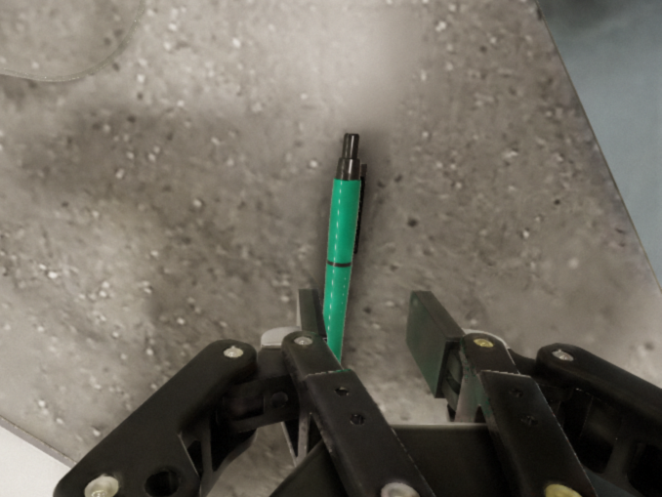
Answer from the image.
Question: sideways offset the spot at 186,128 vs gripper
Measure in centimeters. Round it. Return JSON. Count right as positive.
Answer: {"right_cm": -7}

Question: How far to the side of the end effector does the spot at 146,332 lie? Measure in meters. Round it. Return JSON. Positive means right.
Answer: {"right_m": -0.09}

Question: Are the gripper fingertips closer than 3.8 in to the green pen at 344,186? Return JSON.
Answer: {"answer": true}

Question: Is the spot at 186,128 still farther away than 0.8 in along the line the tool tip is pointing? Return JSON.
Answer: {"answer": true}

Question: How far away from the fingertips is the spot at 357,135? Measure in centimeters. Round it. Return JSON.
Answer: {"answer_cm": 7}

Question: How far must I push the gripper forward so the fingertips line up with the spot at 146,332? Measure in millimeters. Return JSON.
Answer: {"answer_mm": 43}

